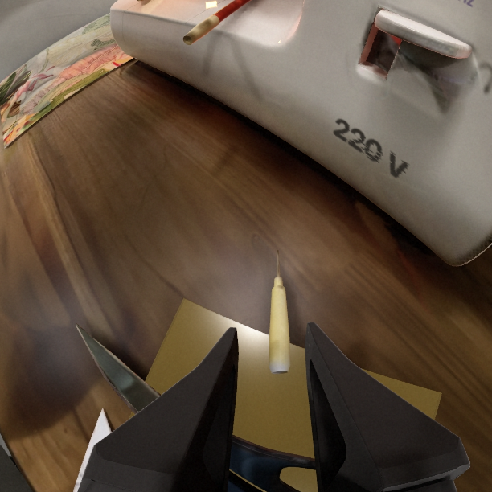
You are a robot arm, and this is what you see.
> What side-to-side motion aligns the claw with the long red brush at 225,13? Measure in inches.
left 1.0 in
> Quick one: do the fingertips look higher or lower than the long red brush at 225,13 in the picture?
lower
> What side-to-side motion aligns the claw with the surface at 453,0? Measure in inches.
right 2.4 in
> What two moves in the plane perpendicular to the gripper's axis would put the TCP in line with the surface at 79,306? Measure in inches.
left 4.5 in / down 0.6 in
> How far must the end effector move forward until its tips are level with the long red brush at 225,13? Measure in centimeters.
approximately 8.2 cm
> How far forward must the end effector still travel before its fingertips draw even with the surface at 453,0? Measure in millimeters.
approximately 5 mm
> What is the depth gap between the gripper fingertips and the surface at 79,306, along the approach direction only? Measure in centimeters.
approximately 3.0 cm
